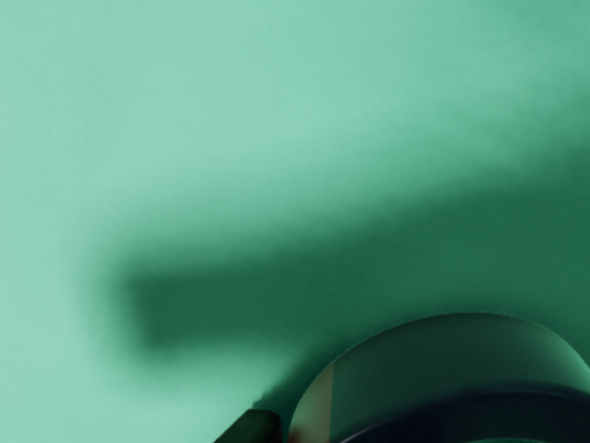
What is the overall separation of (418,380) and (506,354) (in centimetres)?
1.2

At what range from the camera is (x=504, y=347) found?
56 mm

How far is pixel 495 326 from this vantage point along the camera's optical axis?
0.202 feet

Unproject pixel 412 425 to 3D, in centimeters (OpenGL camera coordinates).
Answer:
(1.3, -2.4, -5.0)

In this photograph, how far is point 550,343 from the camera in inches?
2.35

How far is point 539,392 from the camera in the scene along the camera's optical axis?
0.048 metres

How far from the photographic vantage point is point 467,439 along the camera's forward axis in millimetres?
50

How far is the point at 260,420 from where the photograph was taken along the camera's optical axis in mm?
70

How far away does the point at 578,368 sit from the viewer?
0.055m

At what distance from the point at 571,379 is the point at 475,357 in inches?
0.52

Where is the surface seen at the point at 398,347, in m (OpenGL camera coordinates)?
(0.014, -0.017, -0.062)

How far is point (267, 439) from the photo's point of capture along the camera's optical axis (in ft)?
0.210

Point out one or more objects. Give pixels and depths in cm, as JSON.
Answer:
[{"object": "magnet", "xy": [475, 385], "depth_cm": 4.9}]

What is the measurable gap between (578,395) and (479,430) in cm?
1.3
